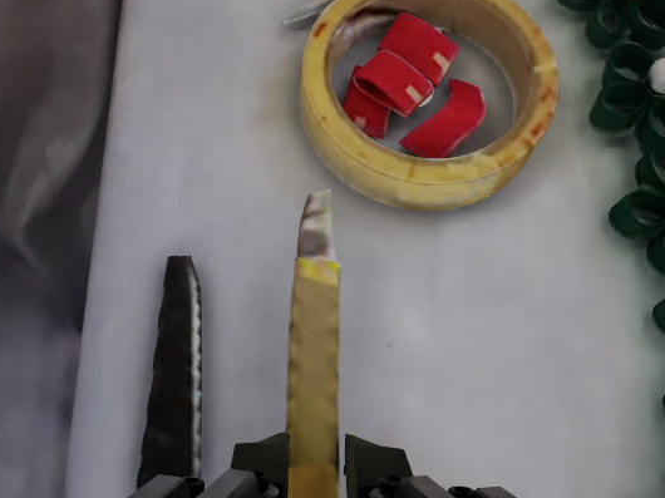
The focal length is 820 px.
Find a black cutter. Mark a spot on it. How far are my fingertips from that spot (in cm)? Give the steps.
Where the fingertips would meet: pixel (313, 442), depth ≈ 23.1 cm
Black cutter: pixel (181, 380), depth ≈ 26.5 cm
Ahead = object depth − fingertip depth = 26.5 − 23.1 = 3.4 cm
Right of the fingertips ≈ -4.1 cm
Down from the fingertips ≈ -1.2 cm
Total distance = √(ahead² + right² + down²) = √(3.4² + (-4.1)² + (-1.2)²) = 5.5 cm
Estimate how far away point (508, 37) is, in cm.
30.5
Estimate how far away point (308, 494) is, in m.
0.216
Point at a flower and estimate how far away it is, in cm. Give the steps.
Pixel: (653, 95)
Edges: (626, 41), (626, 133)
Span in pixels = 133 − 41 = 92 px
Actual span ≈ 3.6 cm
Distance from the camera = focal length × actual span ÷ span in pixels = 820 × 3.6 ÷ 92 = 32.1 cm
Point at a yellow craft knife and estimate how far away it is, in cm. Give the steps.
Pixel: (323, 326)
Edges: (287, 364), (339, 364)
Span in pixels = 339 − 287 = 52 px
Actual span ≈ 1.5 cm
Distance from the camera = focal length × actual span ÷ span in pixels = 820 × 1.5 ÷ 52 = 23.7 cm
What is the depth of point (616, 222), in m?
0.286
